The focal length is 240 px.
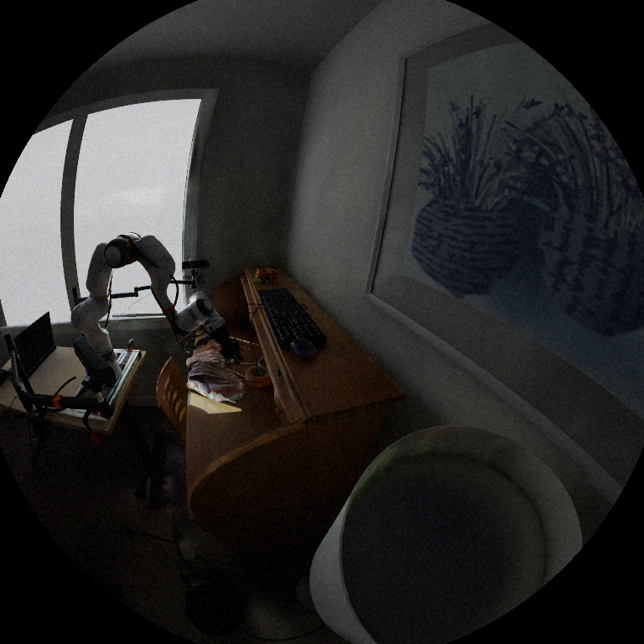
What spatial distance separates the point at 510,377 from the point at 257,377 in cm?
95.9

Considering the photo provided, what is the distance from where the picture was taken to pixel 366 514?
19.4 centimetres

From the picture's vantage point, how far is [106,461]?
3.128 ft

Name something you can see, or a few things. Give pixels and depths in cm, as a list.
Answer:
- laptop (54, 347): 81.5 cm
- black keyboard (283, 327): 66.4 cm
- wooden chair (167, 400): 88.9 cm

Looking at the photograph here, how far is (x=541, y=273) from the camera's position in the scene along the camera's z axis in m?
0.236

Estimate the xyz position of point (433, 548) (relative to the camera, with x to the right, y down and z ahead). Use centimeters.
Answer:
(11.6, 23.7, 14.7)

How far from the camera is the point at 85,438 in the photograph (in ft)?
3.325

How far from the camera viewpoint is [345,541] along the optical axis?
16.4cm

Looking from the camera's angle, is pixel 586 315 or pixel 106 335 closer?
pixel 586 315

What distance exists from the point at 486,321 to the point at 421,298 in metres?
0.166

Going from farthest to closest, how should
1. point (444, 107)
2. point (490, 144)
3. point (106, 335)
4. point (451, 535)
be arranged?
point (106, 335) > point (444, 107) > point (490, 144) > point (451, 535)

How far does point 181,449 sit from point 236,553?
860 mm

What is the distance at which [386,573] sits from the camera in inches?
5.00

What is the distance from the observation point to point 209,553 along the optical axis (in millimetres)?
711

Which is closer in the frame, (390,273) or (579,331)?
(579,331)

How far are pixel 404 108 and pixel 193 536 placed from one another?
1.988 meters

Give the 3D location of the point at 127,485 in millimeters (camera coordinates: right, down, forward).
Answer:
(-1230, 1039, 883)

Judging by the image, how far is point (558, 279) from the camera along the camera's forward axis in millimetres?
211
